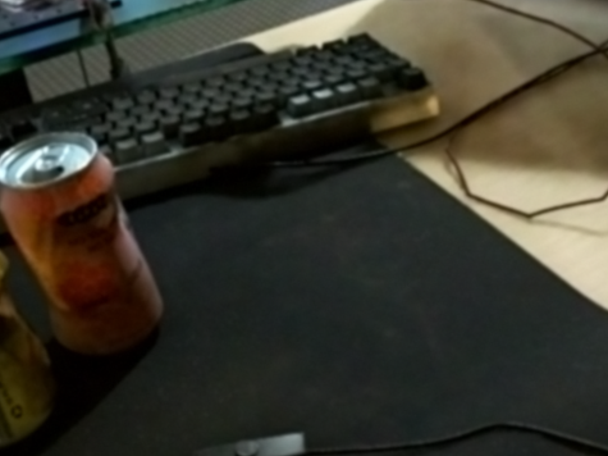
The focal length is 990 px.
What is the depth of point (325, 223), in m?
0.69
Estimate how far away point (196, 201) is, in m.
0.72
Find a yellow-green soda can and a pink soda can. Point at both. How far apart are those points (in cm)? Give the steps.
Yellow-green soda can: pixel (3, 375), depth ≈ 50.9 cm
Pink soda can: pixel (100, 276), depth ≈ 54.8 cm
Offset across the image ≈ 6.4 cm
Depth offset = 54.8 − 50.9 = 3.9 cm
Distance = √(offset across the image² + depth offset²) = √(6.4² + 3.9²) = 7.5 cm
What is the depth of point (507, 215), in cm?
69.0
